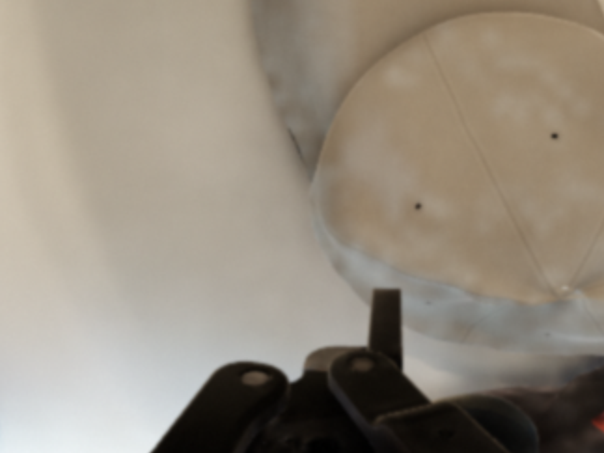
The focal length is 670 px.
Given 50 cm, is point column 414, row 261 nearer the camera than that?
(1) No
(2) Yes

2

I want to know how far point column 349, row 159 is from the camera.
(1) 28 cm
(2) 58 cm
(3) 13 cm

1

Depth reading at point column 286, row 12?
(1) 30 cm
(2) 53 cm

1

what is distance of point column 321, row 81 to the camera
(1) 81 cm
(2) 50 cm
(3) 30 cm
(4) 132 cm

3

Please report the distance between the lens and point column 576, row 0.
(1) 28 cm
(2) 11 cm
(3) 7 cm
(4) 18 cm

1

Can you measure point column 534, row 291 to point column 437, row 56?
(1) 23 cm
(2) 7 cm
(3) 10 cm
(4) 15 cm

3

